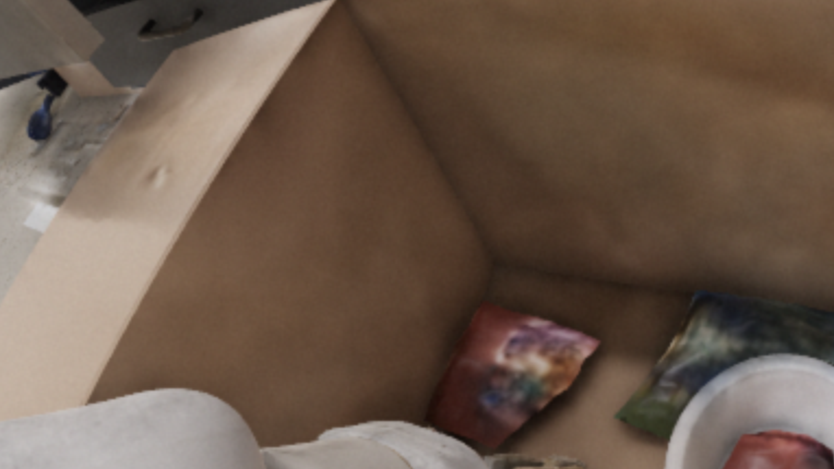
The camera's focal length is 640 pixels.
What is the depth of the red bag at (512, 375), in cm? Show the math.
Real span ≈ 9.9 cm
Edges: (481, 442), (539, 318)
Span in pixels = sqrt((539 - 481)^2 + (442 - 318)^2) = 137 px
Distance from the camera = focal length * real span / span in pixels = 640 * 9.9 / 137 = 46.2 cm
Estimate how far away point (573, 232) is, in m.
0.43
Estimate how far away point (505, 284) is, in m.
0.51
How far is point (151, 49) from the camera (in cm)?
76.6
